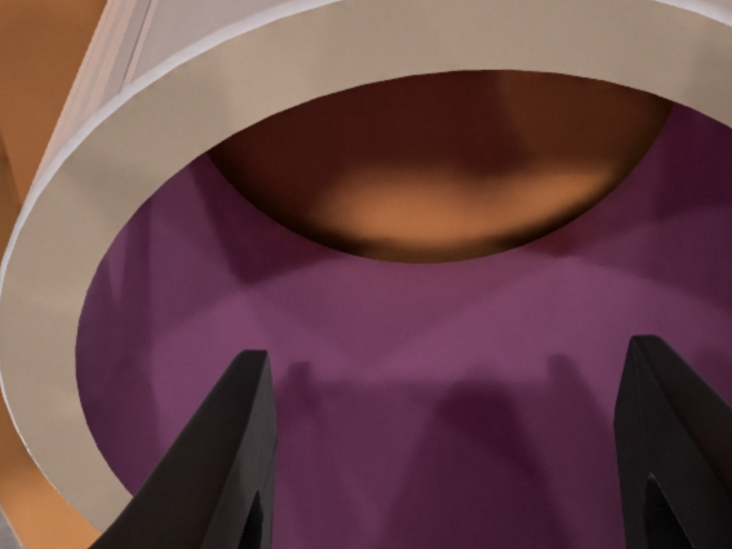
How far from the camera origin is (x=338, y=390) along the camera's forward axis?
0.554ft

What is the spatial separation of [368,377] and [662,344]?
7.7cm

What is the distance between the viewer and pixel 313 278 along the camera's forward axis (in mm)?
186

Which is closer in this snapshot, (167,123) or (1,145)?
(167,123)

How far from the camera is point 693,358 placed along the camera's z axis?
14.8cm

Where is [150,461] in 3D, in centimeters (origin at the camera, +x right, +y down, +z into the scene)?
(-2.7, 2.4, 13.1)

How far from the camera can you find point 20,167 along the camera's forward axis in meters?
0.186

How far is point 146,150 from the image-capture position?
0.091 metres

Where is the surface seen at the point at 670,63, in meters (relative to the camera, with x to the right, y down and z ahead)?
(0.026, -0.018, 0.086)

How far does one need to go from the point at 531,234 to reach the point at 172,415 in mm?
86

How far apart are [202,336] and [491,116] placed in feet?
0.212

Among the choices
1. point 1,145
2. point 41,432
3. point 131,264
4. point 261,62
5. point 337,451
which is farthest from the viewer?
point 1,145

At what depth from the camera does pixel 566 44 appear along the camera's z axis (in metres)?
0.084

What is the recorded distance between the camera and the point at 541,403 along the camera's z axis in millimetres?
165

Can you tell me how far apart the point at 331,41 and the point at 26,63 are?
105 millimetres

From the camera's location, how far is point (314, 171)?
18.7 centimetres

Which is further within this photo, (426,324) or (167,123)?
(426,324)

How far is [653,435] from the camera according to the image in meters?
0.098

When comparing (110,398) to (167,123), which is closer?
(167,123)

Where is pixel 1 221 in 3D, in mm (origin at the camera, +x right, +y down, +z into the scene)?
(-73, -11, 208)

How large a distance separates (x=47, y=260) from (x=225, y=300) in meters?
0.066

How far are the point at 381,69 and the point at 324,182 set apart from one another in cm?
10.3

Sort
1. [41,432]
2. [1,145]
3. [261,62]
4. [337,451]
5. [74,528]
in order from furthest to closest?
1. [74,528]
2. [1,145]
3. [337,451]
4. [41,432]
5. [261,62]
